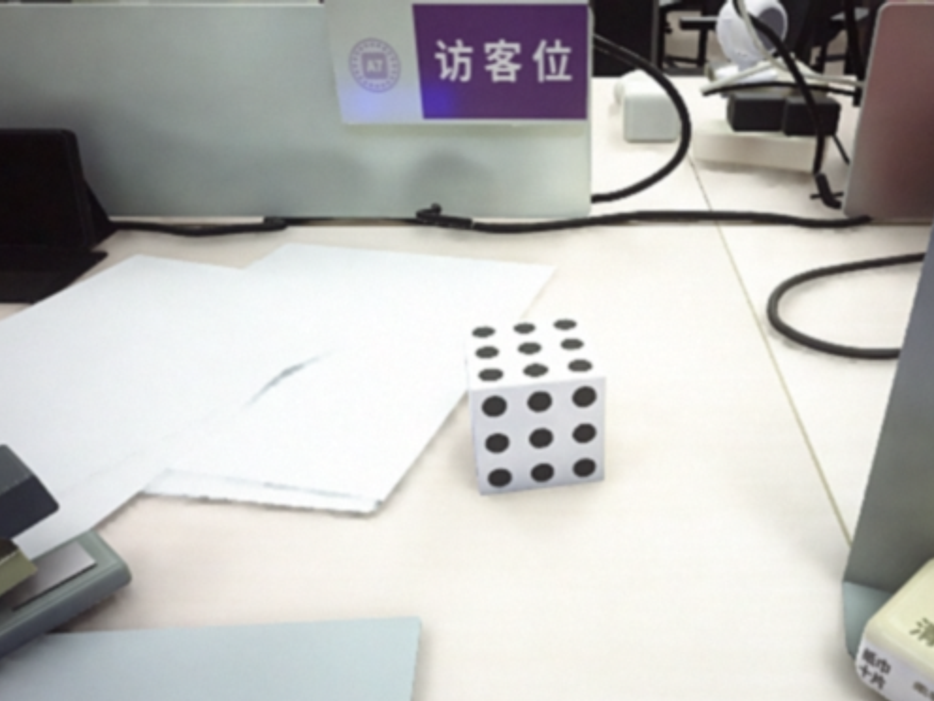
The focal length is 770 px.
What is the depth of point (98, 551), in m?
0.291
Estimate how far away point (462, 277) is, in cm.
52.9
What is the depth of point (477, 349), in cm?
34.0
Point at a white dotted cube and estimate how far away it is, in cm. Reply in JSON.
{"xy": [516, 413], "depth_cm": 32.3}
